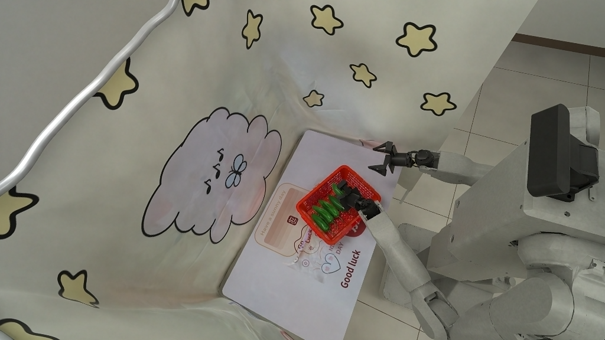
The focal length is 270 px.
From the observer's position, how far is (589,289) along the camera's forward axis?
1.644 feet

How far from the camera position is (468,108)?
2416 millimetres

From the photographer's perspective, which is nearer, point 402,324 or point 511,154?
point 511,154

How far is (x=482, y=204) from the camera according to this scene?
714 mm

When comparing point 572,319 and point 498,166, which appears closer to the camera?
point 572,319

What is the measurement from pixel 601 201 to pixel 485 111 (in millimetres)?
2228

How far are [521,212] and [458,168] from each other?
52.2cm

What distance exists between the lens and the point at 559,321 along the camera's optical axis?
492mm

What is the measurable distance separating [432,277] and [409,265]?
2.359 feet

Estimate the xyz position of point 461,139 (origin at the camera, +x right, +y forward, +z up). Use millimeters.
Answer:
(1334, 2297, 255)

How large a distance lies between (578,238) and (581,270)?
58 mm

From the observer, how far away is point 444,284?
151.9 centimetres

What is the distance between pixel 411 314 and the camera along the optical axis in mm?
1799

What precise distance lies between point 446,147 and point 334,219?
144.8cm

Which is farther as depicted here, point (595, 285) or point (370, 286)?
point (370, 286)

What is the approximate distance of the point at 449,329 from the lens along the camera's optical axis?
0.82m

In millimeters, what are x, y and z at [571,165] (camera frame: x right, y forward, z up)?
(445, 454, 7)

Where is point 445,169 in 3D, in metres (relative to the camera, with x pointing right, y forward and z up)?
(0.534, 1.021, 0.001)

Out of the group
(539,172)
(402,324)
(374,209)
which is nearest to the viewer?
(539,172)

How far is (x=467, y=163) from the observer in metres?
1.02

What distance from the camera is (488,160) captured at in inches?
86.17

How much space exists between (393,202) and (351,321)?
35.81 inches

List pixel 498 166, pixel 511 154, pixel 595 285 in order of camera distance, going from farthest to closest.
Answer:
pixel 498 166
pixel 511 154
pixel 595 285
